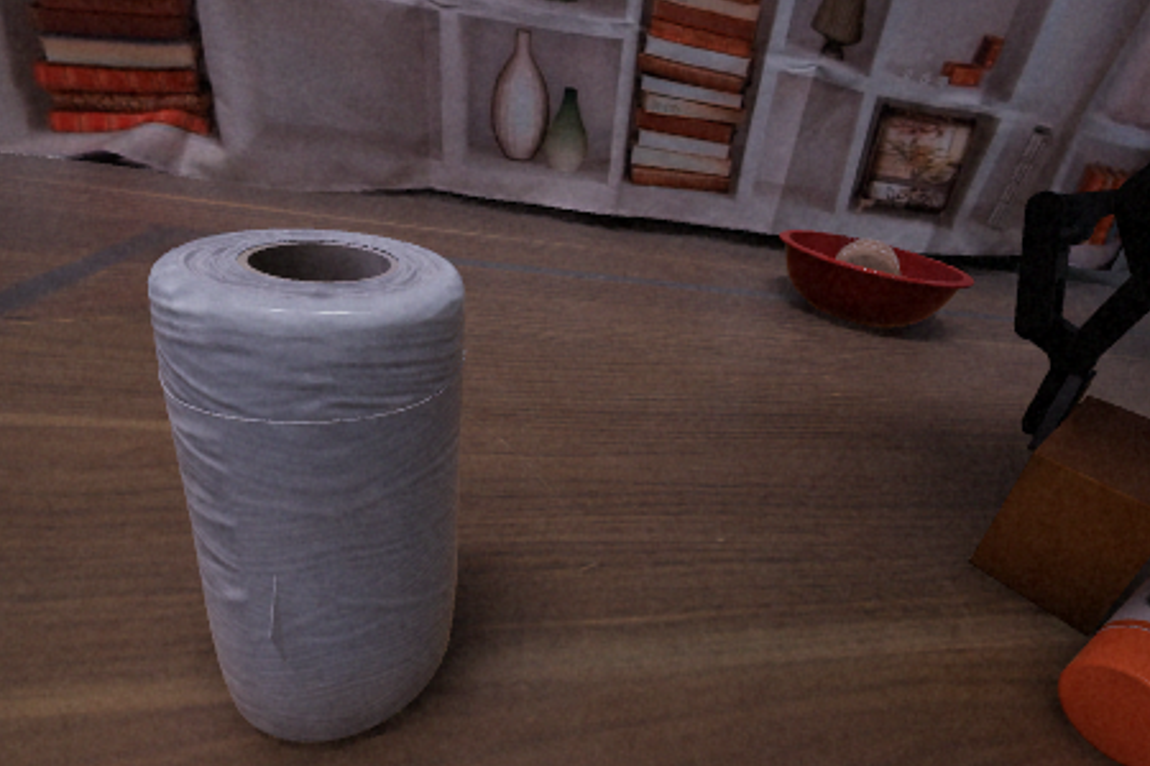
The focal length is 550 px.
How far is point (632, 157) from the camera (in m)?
0.624
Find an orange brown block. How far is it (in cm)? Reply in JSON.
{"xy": [1125, 476], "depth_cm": 18.3}
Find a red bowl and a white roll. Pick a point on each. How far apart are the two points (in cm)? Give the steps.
Red bowl: at (811, 266), depth ≈ 45.9 cm
White roll: at (254, 330), depth ≈ 7.6 cm
Gap in the image plane ≈ 22.1 cm
Depth gap = 45.9 - 7.6 = 38.3 cm
Distance = √(gap in the image plane² + depth gap²) = √(22.1² + 38.3²) = 44.2 cm
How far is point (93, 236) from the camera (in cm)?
35.6
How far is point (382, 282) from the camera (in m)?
0.092
